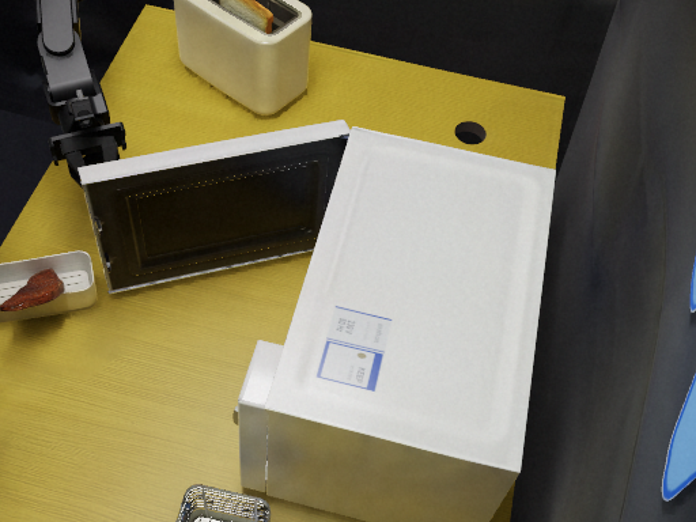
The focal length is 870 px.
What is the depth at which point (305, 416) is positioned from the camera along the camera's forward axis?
891 mm

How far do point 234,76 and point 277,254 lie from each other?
35.1 cm

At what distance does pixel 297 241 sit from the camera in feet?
4.23

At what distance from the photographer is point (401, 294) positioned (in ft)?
3.25

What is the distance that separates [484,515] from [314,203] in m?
0.49

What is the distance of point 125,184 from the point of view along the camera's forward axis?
107.8 cm

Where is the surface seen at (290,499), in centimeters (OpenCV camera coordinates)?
(-7.2, 29.6, 107.4)

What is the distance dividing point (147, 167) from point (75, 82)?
0.691 feet

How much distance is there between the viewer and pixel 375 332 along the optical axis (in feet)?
3.14

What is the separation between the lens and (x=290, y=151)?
1.13 metres

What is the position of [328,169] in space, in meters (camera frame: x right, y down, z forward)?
(-0.027, -0.124, 1.183)

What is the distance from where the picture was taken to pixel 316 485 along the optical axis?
102.1cm

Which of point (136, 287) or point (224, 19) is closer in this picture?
point (136, 287)

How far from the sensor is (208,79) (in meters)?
1.52

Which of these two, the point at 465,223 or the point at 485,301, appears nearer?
the point at 485,301

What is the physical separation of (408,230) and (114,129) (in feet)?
1.43

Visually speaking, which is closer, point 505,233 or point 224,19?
point 505,233
